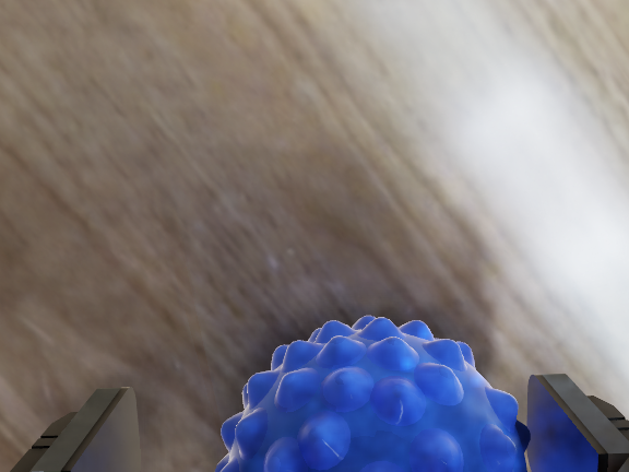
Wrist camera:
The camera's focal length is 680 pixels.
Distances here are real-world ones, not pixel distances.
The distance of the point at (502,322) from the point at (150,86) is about 10.0 cm.
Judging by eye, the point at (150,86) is 15.6 cm from the camera.
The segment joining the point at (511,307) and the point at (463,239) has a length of 2.1 cm.
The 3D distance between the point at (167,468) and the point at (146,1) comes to 11.3 cm.
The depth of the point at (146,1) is 15.2 cm.
